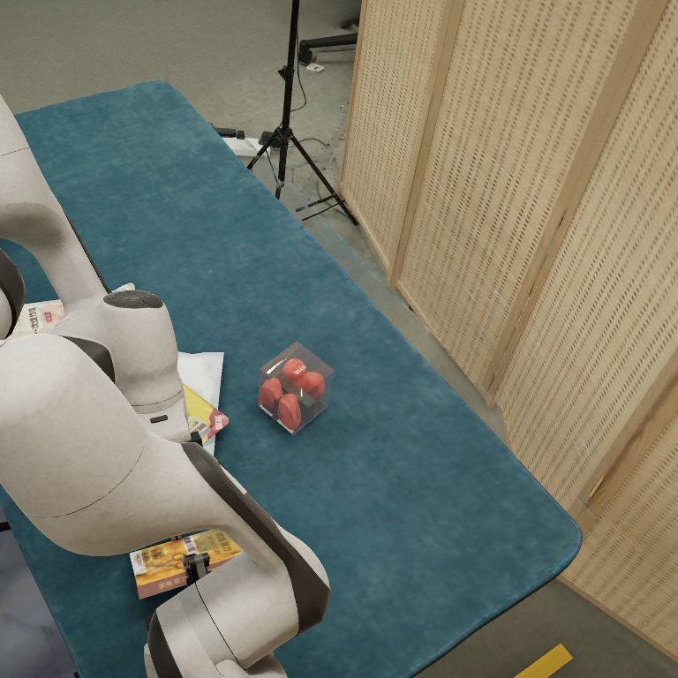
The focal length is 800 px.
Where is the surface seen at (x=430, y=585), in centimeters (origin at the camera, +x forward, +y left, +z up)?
(112.6, -12.9, -34.8)

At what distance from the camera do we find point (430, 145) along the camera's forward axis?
211.6 centimetres

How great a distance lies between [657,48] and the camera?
141.6 centimetres

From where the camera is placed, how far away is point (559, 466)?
1847 mm

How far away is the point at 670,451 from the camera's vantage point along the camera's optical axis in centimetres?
147.1

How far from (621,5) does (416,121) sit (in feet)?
2.461

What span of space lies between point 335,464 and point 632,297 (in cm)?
68.4

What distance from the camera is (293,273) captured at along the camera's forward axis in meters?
1.500

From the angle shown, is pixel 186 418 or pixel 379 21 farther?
pixel 379 21

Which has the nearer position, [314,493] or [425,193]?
[314,493]

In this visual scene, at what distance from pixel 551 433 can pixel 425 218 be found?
0.726 metres

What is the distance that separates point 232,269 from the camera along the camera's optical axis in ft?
4.880

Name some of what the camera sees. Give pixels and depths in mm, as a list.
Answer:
- light stand [289,70]: 2161 mm

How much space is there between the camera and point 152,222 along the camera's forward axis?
154.7 cm

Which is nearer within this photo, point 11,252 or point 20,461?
point 20,461

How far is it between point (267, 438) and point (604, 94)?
957 mm

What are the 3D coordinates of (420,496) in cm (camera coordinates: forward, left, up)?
(121.8, -12.5, -24.1)

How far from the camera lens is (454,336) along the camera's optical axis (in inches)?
92.30
